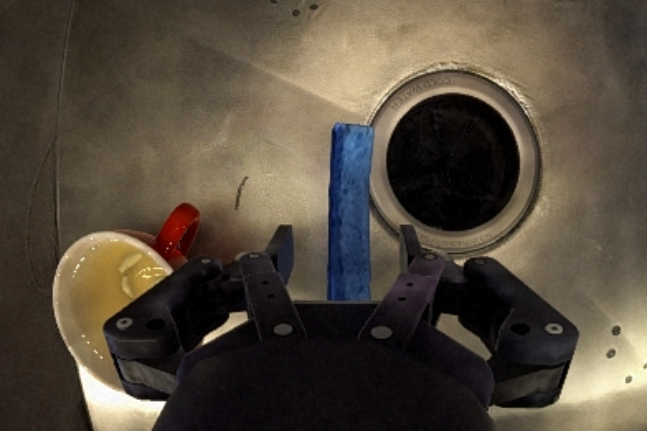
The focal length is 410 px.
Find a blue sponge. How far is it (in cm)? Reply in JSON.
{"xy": [344, 283], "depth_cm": 17.4}
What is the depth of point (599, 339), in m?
0.244
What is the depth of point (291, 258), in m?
0.191
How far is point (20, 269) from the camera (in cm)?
19.1
